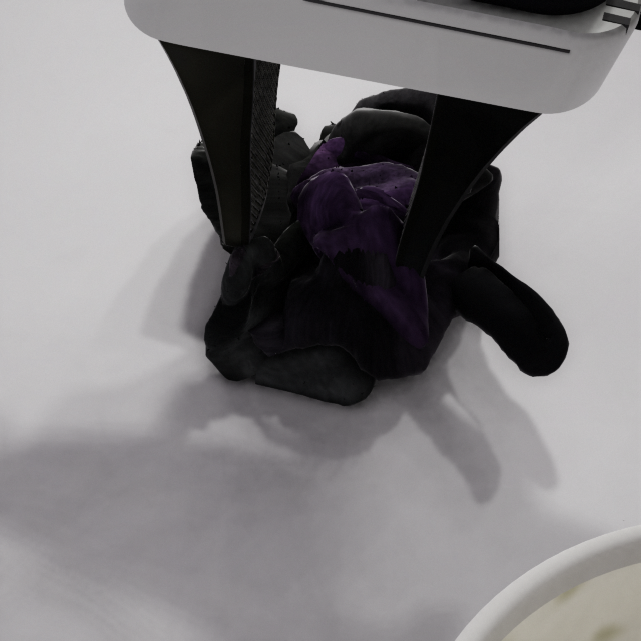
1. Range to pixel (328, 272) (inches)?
It's 15.2 inches away.
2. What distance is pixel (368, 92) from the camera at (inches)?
The camera is 19.4 inches from pixel (368, 92).
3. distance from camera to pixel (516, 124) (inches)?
13.5 inches from the camera.
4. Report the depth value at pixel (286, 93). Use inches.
19.2 inches, roughly.
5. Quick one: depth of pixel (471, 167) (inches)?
Around 14.1 inches.
